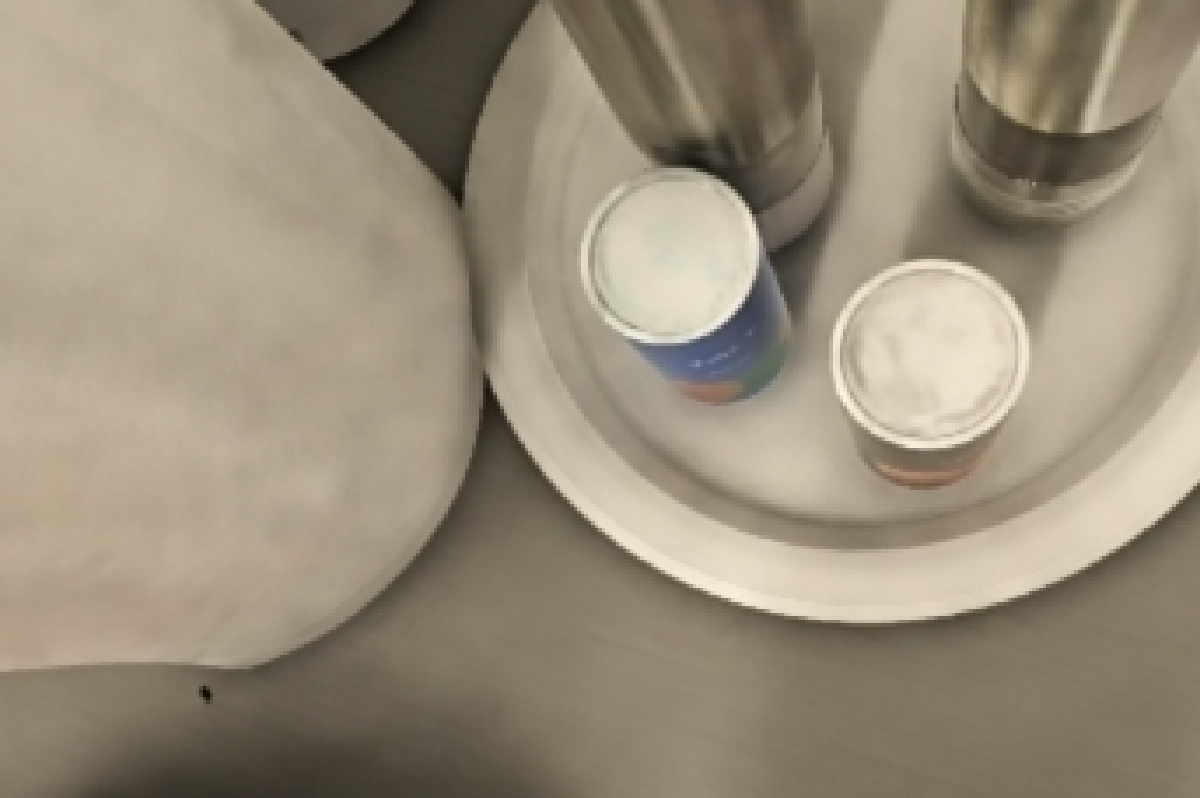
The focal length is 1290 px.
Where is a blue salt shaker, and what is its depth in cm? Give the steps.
Pixel: (690, 309)
Opposite edges: (631, 346), (755, 222)
Apparent span = sqrt((755 - 631)^2 + (346 - 222)^2) = 175 px
Actual span ≈ 3.9 cm
Depth = focal length * actual span / apparent span = 1290 * 3.9 / 175 = 28.7 cm
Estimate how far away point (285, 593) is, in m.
0.329
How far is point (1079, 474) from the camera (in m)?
0.339
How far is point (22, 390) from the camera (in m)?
0.199
